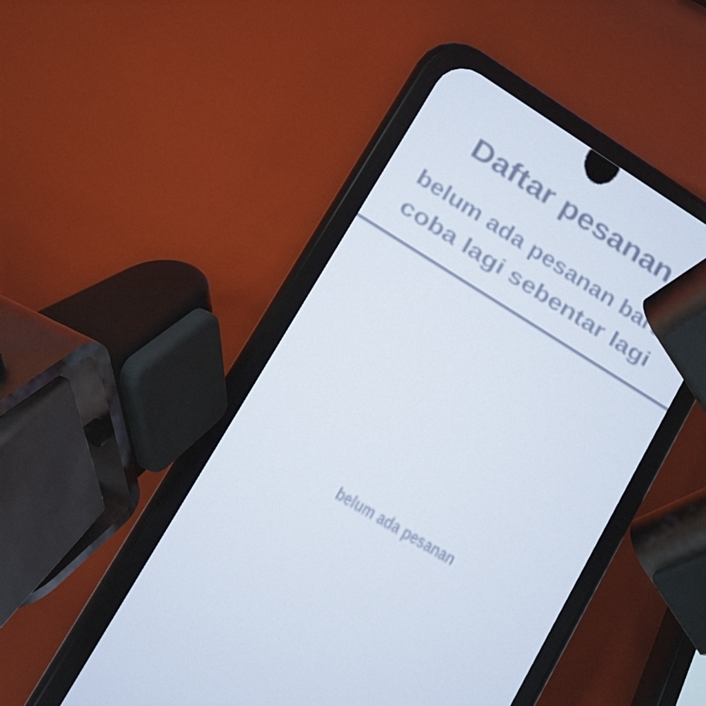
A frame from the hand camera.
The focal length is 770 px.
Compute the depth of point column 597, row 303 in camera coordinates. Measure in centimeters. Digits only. 14.5
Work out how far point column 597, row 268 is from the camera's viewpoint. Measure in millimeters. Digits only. 145
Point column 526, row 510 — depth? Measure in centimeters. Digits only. 14.1
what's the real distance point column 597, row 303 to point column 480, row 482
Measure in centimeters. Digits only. 4.0
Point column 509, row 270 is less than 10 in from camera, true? Yes
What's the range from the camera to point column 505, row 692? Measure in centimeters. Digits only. 13.9
